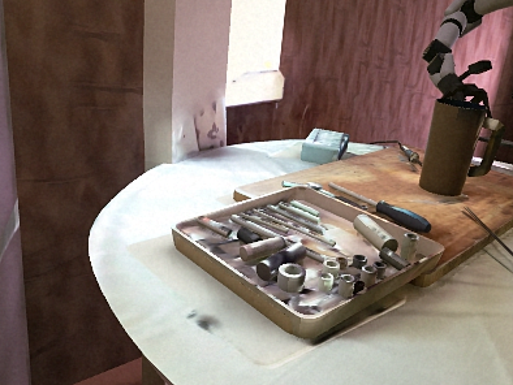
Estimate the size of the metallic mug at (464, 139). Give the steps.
Actual size ≈ 21.7 cm
Opposite edges: (454, 196), (472, 102)
Size in pixels = √((472 - 454)² + (196 - 102)²) = 96 px
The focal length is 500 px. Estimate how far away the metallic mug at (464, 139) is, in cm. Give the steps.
Depth = focal length × actual size / size in pixels = 500 × 21.7 / 96 = 113.0 cm
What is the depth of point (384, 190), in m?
1.11
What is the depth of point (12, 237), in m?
0.96
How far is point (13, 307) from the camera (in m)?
0.96
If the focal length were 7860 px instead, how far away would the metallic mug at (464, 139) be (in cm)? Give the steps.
Depth = focal length × actual size / size in pixels = 7860 × 21.7 / 96 = 1776.7 cm
